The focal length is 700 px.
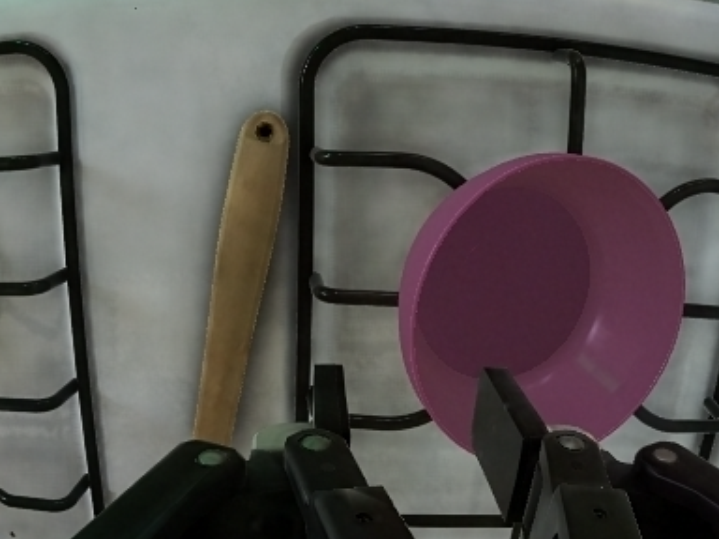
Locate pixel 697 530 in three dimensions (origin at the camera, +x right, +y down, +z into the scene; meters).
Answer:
(0.067, 0.048, 0.120)

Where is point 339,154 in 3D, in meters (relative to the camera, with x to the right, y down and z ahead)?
(-0.007, -0.046, 0.281)

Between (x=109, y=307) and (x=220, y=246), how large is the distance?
0.067 meters

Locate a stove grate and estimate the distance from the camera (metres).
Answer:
(306, 100), 0.300 metres

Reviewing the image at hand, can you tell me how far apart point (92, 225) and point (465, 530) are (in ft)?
0.865

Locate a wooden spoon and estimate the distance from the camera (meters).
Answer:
(249, 174), 0.293 meters

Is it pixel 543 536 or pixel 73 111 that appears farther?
pixel 73 111

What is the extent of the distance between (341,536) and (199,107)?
245 mm

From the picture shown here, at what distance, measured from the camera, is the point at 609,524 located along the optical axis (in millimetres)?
97

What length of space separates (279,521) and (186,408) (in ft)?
0.751

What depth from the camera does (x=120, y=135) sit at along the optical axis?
30.1 cm

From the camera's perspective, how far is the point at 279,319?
0.324 m

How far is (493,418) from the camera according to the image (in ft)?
0.515

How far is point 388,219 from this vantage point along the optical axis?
0.340 meters

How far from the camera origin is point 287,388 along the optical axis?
0.334 m

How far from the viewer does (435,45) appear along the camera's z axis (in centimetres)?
30.6

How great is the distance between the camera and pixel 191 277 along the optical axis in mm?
318
